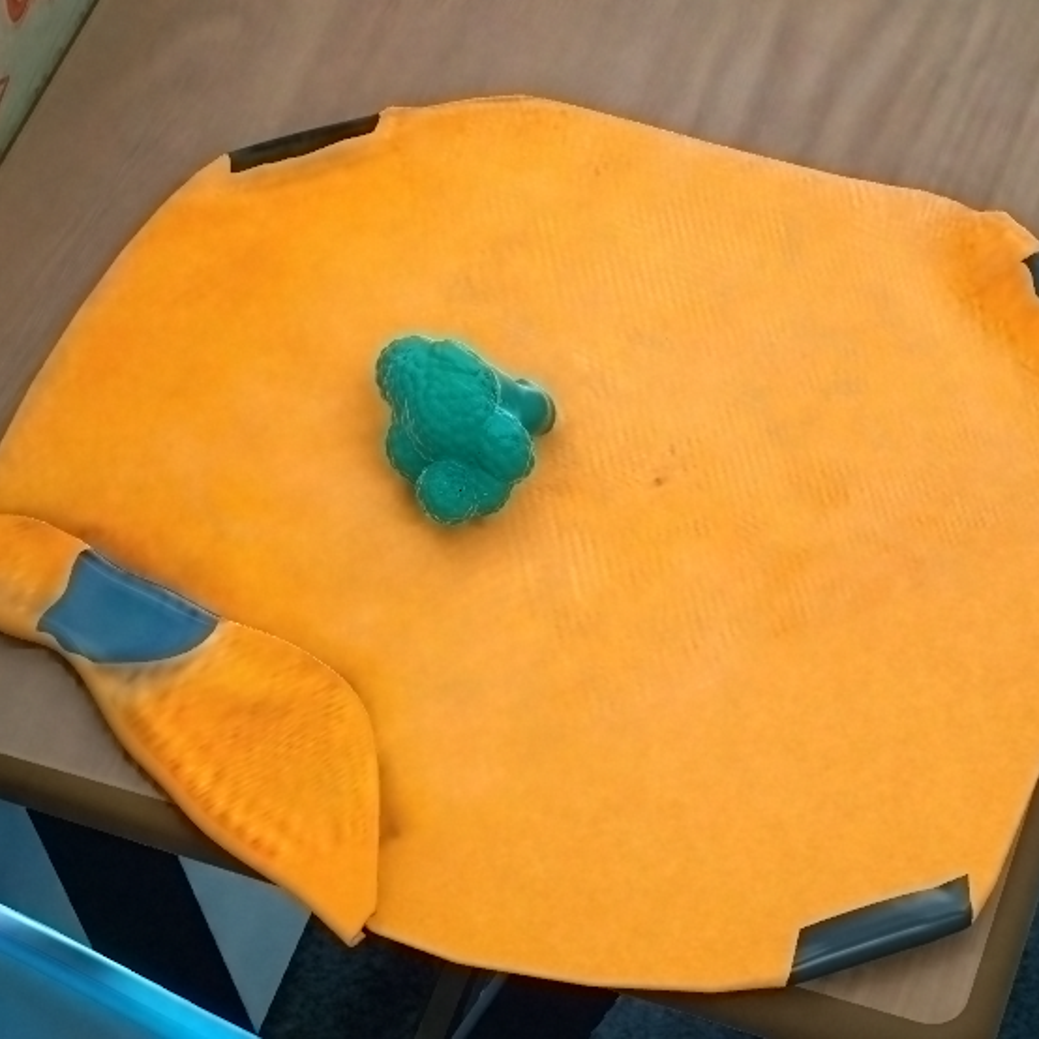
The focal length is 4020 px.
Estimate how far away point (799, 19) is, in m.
1.200
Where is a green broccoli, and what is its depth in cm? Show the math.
Location: (464, 467)
Opposite edges: (416, 485), (484, 362)
Apparent size = sqrt((484 - 416)**2 + (485 - 362)**2) = 141 px
Real size ~ 3.7 cm
Depth = focal length * real size / apparent size = 4020 * 3.7 / 141 = 105.5 cm
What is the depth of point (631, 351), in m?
1.105
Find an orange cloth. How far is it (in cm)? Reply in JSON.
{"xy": [904, 492], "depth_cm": 107.6}
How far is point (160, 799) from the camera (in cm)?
100.2
